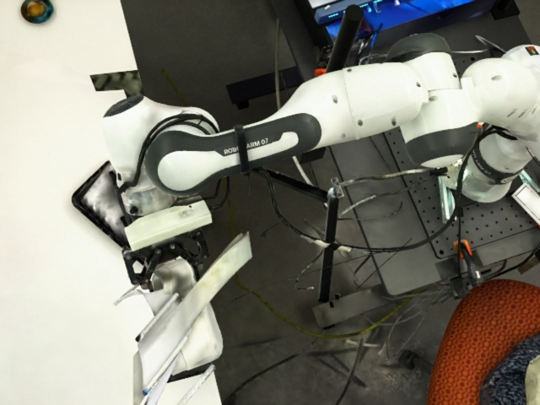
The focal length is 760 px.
(1) What's the straight distance from the small round dish at column 38, row 10 over to the white headset at column 191, row 332? No need to be exact.
Solution: Approx. 0.9 m
(2) Determine whether pixel column 109, row 99 is located at a distance greater than 4 m from the camera.
Solution: No
(3) Looking at this photo, what's the depth of pixel column 396, row 382? No need to be exact.
Solution: Approx. 2.3 m
(4) Compute the depth of the small round dish at column 38, row 10 in camera coordinates. No need to be exact.
Solution: Approx. 1.7 m
